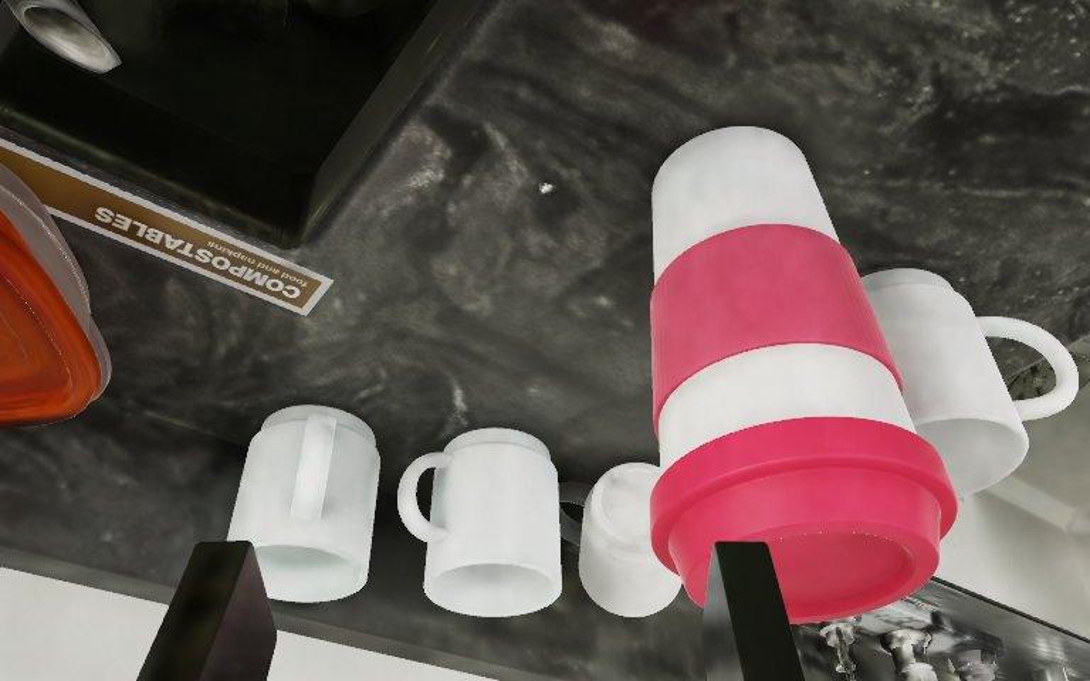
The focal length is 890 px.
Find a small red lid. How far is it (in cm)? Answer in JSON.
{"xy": [796, 490], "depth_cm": 25.1}
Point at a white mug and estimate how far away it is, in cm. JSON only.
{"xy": [515, 480], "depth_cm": 51.0}
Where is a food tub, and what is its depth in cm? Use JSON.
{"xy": [24, 214], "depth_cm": 33.8}
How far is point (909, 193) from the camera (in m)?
0.40
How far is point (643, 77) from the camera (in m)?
0.35
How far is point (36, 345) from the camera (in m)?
0.39
